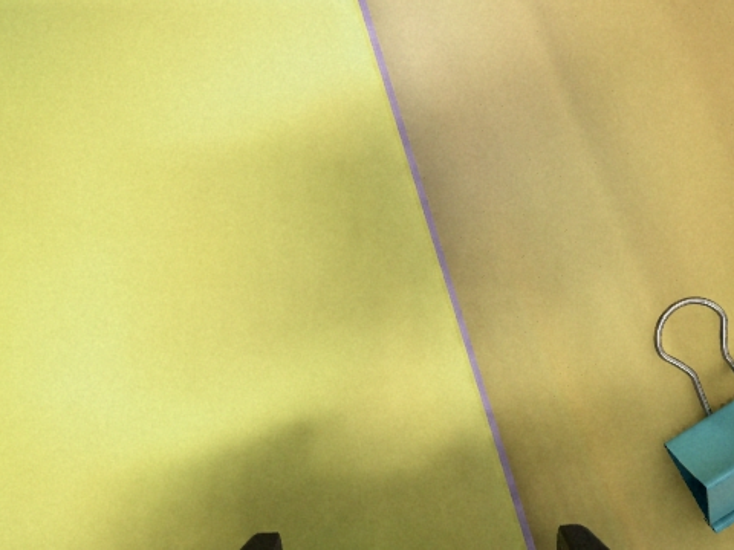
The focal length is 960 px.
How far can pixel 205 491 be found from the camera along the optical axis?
0.598 feet

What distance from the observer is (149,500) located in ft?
0.596

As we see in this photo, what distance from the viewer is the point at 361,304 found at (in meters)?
0.182

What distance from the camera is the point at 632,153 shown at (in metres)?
0.188

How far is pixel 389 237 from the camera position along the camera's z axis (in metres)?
0.181

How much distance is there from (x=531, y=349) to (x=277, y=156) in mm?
62

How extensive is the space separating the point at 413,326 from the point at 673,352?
2.10 inches

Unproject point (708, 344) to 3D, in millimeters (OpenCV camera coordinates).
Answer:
(69, 14, 191)

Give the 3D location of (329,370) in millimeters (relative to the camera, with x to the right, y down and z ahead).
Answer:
(-7, 18, 182)

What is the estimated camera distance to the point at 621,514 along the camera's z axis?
7.57 inches

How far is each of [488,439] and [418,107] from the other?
66 millimetres

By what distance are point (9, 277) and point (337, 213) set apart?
61 mm

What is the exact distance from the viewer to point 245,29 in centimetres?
17.7

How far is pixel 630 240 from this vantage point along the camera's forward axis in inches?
7.43
